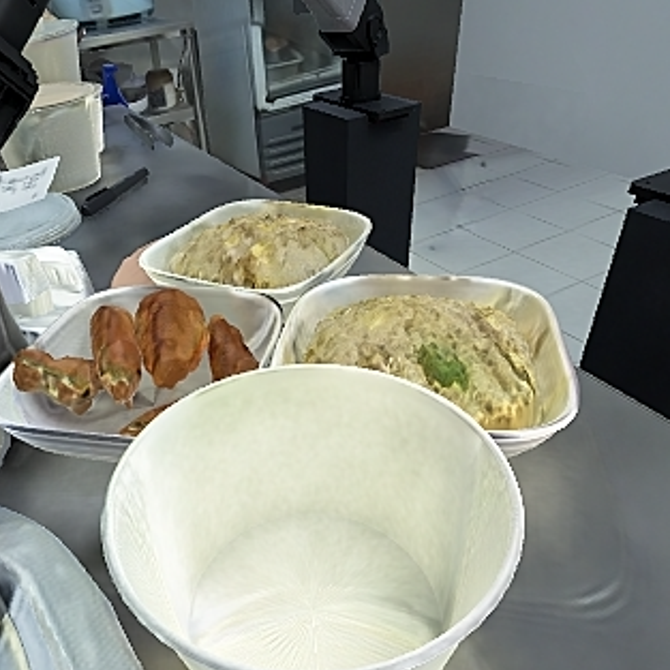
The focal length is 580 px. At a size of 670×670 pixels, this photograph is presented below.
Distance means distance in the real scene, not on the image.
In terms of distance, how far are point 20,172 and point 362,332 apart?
0.42 metres

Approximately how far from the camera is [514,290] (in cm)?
36.9

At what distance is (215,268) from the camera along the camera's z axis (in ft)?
1.32

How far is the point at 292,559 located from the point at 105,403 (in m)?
0.16

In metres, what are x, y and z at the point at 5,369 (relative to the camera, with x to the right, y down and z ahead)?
(-0.189, 0.019, 0.306)

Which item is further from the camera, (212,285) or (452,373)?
(212,285)

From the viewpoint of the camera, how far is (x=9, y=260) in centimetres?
36.9

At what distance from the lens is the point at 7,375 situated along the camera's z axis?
30.3cm

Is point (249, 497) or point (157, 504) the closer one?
point (157, 504)

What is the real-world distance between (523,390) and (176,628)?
192 millimetres

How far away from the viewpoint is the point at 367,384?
248mm

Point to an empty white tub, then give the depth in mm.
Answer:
[335, 626], 231 mm

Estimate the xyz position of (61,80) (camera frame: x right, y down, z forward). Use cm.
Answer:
(-37.1, -34.1, 76.3)

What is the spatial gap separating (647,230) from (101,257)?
51.2 cm

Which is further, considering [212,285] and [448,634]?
[212,285]

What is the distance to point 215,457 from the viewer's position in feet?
0.81

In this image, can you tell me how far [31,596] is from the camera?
5.89 inches

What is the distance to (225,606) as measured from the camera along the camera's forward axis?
23.6 cm
